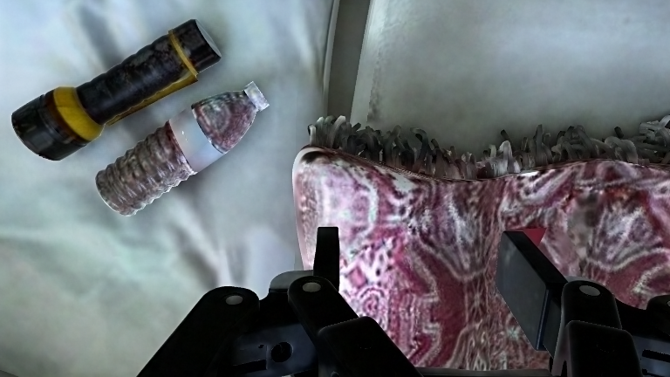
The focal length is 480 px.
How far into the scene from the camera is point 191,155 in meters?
0.48

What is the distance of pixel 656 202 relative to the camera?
1.363ft

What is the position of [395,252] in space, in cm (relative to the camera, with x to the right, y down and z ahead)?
(4.7, 4.9, 37.1)

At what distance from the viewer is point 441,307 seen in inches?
14.94

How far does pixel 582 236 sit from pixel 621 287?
0.184 feet

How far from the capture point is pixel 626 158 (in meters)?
0.44

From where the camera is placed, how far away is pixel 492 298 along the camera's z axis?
0.42 metres

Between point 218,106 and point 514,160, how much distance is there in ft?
0.94

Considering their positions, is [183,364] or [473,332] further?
[473,332]

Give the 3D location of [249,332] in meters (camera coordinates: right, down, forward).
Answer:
(-0.020, 0.034, 0.113)

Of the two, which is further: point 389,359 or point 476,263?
point 476,263

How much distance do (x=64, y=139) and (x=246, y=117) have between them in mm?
181

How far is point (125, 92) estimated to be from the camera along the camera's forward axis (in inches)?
19.05

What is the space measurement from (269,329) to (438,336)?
0.29m

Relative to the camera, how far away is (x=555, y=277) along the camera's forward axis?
0.435ft

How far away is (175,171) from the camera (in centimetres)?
48.8

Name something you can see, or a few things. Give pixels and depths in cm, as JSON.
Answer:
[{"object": "clear plastic bottle", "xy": [125, 190], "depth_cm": 48.4}]
